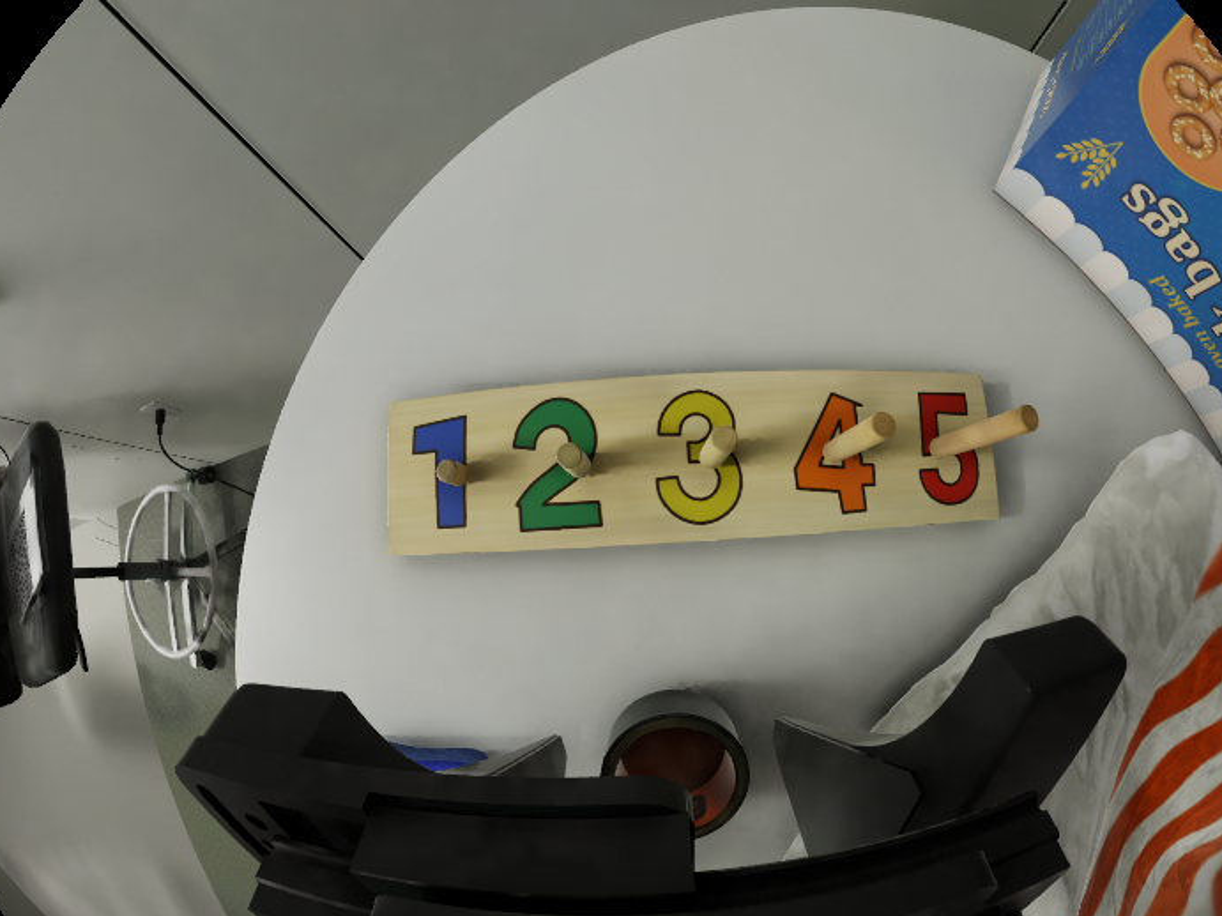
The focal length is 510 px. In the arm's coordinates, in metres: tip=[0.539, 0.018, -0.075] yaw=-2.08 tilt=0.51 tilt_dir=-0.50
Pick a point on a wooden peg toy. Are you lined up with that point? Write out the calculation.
Wooden peg toy: pixel (504, 460)
Where the gripper would land: (668, 722)
Gap right in the picture ≈ -0.046 m
Gap up in the picture ≈ 0.093 m
Picture right, in the arm's axes = (cos(yaw), sin(yaw)) = (cos(-2.08), sin(-2.08)) = (-0.487, -0.873)
Picture up, in the arm's axes = (-sin(yaw), cos(yaw)) = (0.873, -0.487)
Move = gap right * picture right + gap up * picture up = -0.046 * (-0.487, -0.873) + 0.093 * (0.873, -0.487) = (0.104, -0.005) m
Goal = tip + move = (0.539, 0.018) + (0.104, -0.005) = (0.643, 0.013) m
Distance to move = sqrt(0.104^2 + (-0.005)^2) = 0.104 m
Lined up (within 0.02 m)? 0.104 >= 0.02, so no
